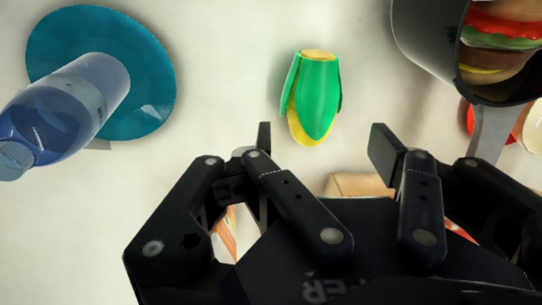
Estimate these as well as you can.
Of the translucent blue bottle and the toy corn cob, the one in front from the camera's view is the translucent blue bottle.
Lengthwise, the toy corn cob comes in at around 7 cm.
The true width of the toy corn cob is 5 cm.
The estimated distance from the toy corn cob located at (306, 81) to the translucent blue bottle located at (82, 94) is 13 cm.
